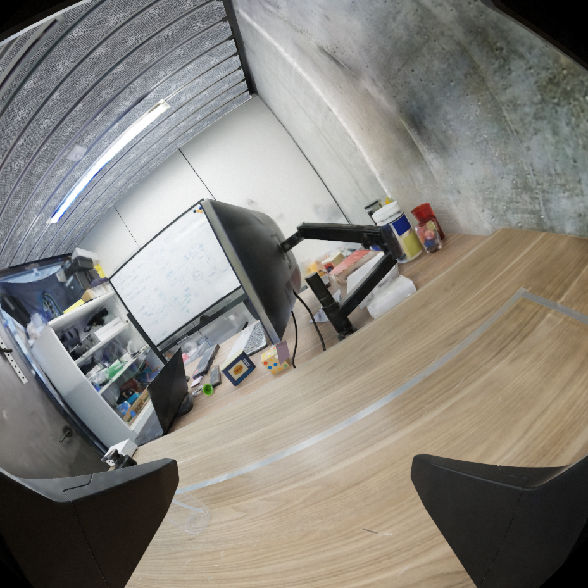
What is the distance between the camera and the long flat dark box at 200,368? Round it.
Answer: 117cm.
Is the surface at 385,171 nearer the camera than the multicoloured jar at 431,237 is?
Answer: No.
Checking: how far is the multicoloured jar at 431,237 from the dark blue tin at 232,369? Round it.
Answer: 79cm.
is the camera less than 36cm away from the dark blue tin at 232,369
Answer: No.
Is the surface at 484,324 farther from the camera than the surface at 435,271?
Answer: No.
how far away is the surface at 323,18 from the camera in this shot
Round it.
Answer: 56cm.
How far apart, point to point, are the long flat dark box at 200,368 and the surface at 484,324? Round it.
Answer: 114cm.
